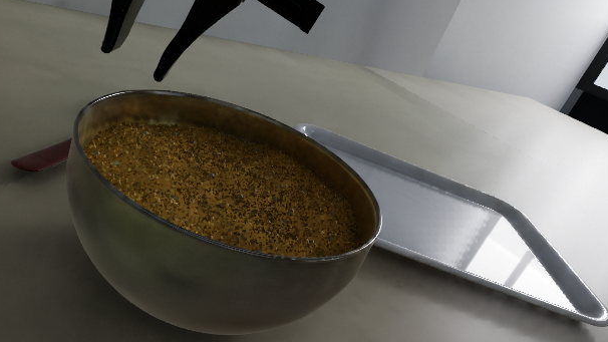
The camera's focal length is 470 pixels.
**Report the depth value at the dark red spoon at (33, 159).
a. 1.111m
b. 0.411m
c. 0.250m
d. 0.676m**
c.

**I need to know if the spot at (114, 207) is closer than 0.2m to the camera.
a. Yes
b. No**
a.

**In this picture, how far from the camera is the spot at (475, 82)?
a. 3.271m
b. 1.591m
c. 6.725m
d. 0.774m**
b.

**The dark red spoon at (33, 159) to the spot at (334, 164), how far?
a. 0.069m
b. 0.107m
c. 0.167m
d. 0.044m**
c.

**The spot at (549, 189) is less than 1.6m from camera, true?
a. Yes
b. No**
a.

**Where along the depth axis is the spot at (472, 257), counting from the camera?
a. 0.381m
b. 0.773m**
a.

